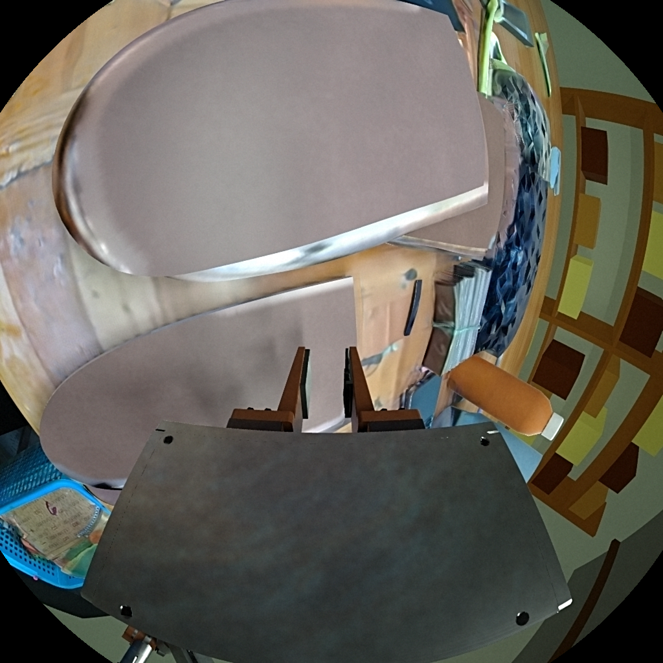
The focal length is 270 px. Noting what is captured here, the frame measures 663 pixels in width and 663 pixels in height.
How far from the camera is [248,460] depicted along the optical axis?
8.5cm

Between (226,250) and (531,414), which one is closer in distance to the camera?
(226,250)

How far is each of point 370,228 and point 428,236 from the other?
0.214ft

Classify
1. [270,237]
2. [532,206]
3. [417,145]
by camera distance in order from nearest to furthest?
[270,237], [417,145], [532,206]

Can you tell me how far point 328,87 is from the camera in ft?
0.32

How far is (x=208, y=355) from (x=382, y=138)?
0.17m

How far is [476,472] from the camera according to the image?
77 mm

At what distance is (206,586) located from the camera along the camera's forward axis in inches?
1.75

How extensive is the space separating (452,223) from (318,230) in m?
0.14

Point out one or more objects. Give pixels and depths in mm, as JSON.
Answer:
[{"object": "orange bottle", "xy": [526, 401], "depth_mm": 326}, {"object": "green strip", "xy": [484, 74], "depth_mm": 201}]

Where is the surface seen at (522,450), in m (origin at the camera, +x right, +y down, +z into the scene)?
(0.320, 0.199, 0.350)

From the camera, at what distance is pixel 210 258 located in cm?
10.6

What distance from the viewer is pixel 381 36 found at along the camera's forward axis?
0.09m

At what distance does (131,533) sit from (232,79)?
6.73 inches

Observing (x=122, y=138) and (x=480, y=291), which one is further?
(x=480, y=291)

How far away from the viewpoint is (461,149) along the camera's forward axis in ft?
0.54

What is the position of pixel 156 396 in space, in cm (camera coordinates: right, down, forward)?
(-12.1, 4.5, 15.8)

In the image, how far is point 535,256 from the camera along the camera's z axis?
353mm
